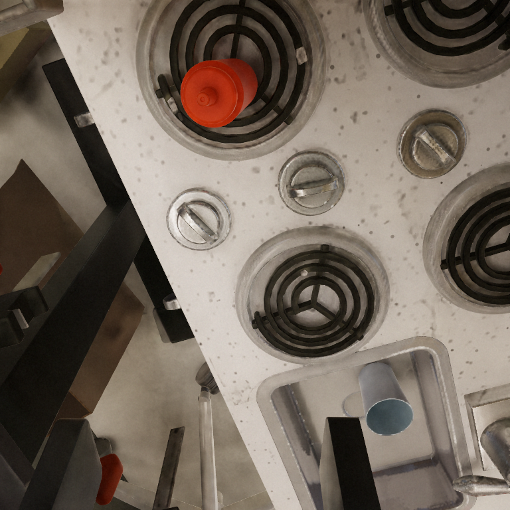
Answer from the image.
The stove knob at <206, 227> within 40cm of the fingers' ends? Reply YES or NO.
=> YES
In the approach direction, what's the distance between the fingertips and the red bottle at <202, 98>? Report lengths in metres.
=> 0.174m
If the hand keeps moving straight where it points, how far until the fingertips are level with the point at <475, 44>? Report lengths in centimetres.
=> 28.3cm
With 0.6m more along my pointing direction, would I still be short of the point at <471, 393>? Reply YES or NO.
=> NO
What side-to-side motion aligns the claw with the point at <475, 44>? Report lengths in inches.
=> 6.3in right
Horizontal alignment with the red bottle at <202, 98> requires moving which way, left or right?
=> left
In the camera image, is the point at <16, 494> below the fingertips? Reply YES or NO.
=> YES
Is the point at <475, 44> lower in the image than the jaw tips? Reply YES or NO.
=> NO
